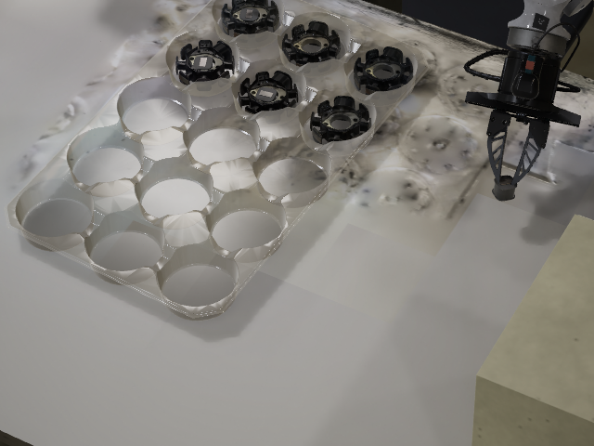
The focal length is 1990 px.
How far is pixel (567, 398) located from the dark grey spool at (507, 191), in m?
roughly 0.50 m
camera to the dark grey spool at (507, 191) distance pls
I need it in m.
roughly 2.56 m
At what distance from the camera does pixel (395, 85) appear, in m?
roughly 2.77 m
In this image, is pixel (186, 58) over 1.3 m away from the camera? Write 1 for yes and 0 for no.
1
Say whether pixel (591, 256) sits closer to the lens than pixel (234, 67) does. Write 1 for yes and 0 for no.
1
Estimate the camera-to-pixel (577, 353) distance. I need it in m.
roughly 2.15 m
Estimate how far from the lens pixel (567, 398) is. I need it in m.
roughly 2.11 m
